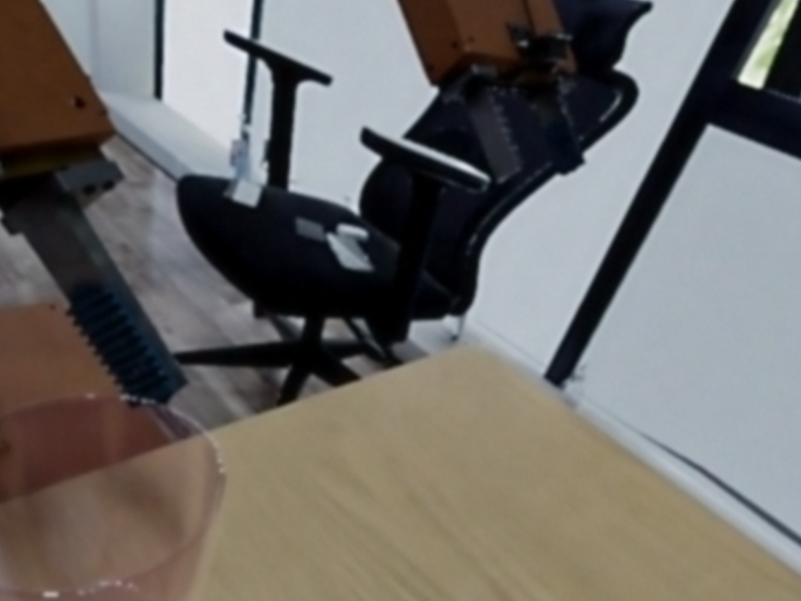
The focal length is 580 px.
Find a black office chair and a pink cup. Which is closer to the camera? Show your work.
Black office chair: pixel (419, 223), depth ≈ 100.2 cm
Pink cup: pixel (125, 537), depth ≈ 23.0 cm
Depths: 23.0 < 100.2
Closer to the camera: pink cup
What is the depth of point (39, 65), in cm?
18.1
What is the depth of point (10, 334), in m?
1.024
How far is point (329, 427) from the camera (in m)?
0.355
